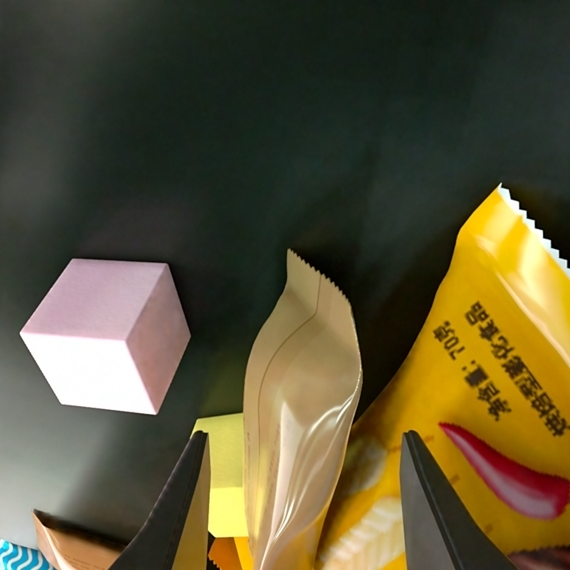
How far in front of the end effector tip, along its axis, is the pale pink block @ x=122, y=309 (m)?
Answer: The pale pink block @ x=122, y=309: 0.058m.
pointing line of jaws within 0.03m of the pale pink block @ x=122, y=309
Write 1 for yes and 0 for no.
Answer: 0
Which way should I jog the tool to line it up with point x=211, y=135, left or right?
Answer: Easy: left.
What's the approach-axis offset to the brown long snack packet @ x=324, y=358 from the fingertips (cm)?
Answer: Something like 2.8cm.
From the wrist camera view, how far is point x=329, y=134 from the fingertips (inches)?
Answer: approx 3.0in
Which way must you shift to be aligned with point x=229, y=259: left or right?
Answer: Confirmed: left.
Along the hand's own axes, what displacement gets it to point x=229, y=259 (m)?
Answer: Shift 0.021m to the left, 0.019m up and 0.072m forward.
